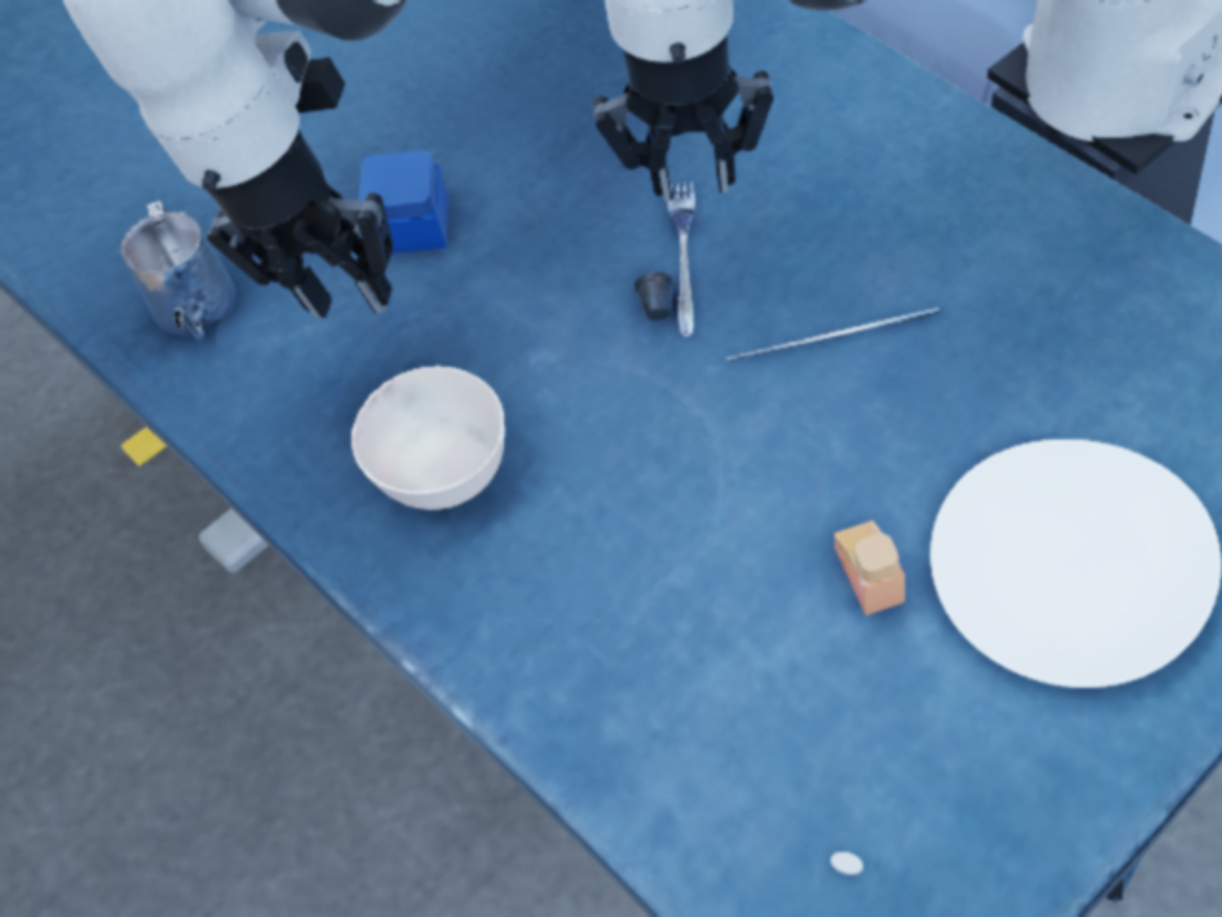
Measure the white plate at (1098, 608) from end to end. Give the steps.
Actual size: about 20.5 cm
Endpoints: (933, 527), (1216, 598)
Apparent size = sqrt((1216 - 933)^2 + (598 - 527)^2) = 292 px
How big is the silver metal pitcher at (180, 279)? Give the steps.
Actual size: about 10.3 cm
Endpoints: (145, 218), (209, 328)
Apparent size = sqrt((209 - 145)^2 + (328 - 218)^2) = 127 px
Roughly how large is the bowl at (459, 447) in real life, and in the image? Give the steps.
Actual size: about 11.7 cm
Endpoints: (380, 488), (484, 384)
Apparent size = sqrt((484 - 380)^2 + (488 - 384)^2) = 147 px
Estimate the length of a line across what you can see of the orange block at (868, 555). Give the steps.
Actual size: about 6.5 cm
Endpoints: (856, 525), (889, 607)
Apparent size = sqrt((889 - 856)^2 + (607 - 525)^2) = 88 px
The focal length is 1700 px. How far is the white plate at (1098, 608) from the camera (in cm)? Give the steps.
Distance = focal length * actual size / apparent size = 1700 * 20.5 / 292 = 119.3 cm
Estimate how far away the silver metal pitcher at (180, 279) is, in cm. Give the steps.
Distance = focal length * actual size / apparent size = 1700 * 10.3 / 127 = 137.9 cm
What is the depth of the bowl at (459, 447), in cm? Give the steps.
Distance = focal length * actual size / apparent size = 1700 * 11.7 / 147 = 135.3 cm
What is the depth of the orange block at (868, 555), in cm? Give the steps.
Distance = focal length * actual size / apparent size = 1700 * 6.5 / 88 = 125.6 cm
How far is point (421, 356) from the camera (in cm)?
139.4
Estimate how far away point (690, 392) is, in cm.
135.1
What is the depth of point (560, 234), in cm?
145.6
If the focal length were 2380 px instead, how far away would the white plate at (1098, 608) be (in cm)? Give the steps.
Distance = focal length * actual size / apparent size = 2380 * 20.5 / 292 = 167.1 cm
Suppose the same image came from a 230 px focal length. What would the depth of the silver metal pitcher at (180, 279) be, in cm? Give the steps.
Distance = focal length * actual size / apparent size = 230 * 10.3 / 127 = 18.7 cm
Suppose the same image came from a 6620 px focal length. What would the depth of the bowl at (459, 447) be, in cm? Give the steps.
Distance = focal length * actual size / apparent size = 6620 * 11.7 / 147 = 526.9 cm
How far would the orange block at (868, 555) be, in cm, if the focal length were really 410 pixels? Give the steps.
Distance = focal length * actual size / apparent size = 410 * 6.5 / 88 = 30.3 cm
